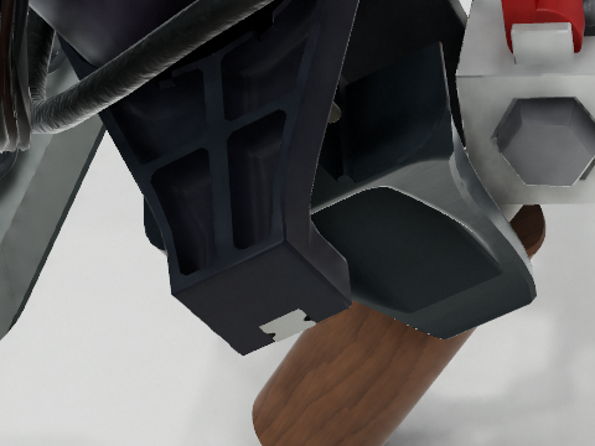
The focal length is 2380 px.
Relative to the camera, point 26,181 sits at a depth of 60.4 inches.
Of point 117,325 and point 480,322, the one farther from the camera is point 117,325.
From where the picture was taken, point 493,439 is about 19.8 inches away.
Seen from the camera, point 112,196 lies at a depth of 22.6 inches.
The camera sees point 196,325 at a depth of 21.2 inches.
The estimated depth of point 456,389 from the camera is 20.3 inches.
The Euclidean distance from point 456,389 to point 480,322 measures 3.2 inches.
